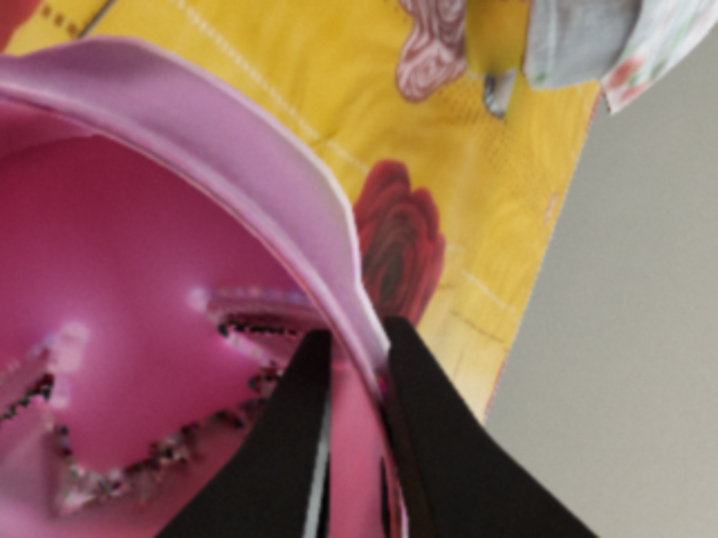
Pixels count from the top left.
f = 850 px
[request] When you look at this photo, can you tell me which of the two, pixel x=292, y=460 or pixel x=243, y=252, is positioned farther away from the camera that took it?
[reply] pixel x=243, y=252
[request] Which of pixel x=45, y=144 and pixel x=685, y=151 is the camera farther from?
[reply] pixel x=685, y=151
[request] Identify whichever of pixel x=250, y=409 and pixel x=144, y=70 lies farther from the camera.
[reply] pixel x=250, y=409
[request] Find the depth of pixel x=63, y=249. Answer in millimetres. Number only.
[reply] 174
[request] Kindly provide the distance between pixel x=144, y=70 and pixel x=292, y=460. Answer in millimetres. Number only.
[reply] 44
